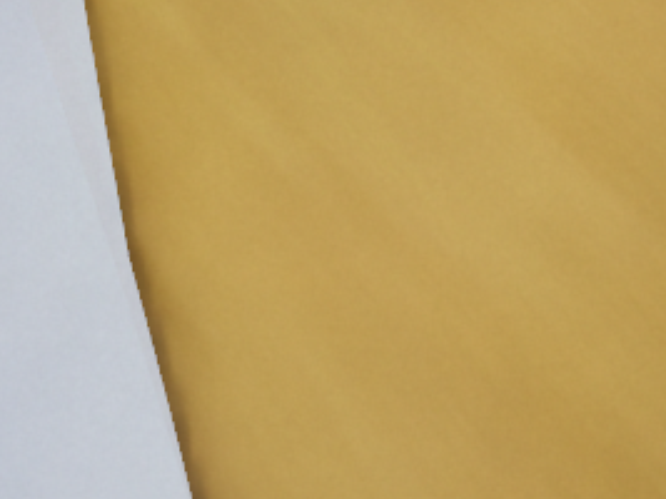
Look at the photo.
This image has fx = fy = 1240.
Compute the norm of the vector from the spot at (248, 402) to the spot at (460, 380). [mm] 25
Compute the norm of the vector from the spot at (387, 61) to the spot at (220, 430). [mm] 64
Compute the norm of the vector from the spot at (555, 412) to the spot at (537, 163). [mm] 39
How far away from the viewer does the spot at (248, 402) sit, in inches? 5.8
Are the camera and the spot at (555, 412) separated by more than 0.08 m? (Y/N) Y
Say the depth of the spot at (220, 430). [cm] 14.5
